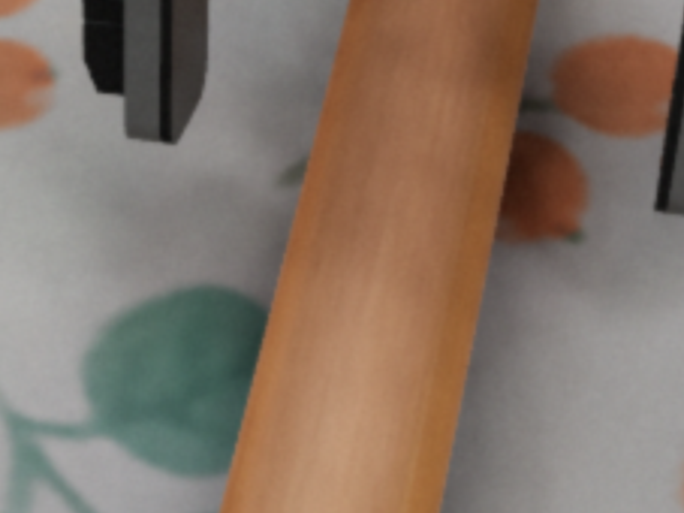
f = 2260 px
From the camera's point of view, which is nearer: point (287, 423) or point (598, 254)?
(A) point (598, 254)
(B) point (287, 423)
B

From the camera's point of view, which is nearer: point (360, 333) or point (4, 170)?
(A) point (4, 170)
(B) point (360, 333)
B

Need depth of point (447, 92) from the camera.
(A) 63.6 cm
(B) 15.3 cm
(C) 31.2 cm
C

Give me the depth of point (167, 245).
(A) 20.3 cm
(B) 7.8 cm
(C) 12.6 cm
(D) 32.7 cm
D

Range to point (402, 149)?
(A) 14.1 cm
(B) 30.5 cm
B

What's the straight distance from point (402, 149) over to point (598, 254)?
(A) 0.5 cm
(B) 3.8 cm
(C) 1.9 cm
(D) 1.0 cm
B

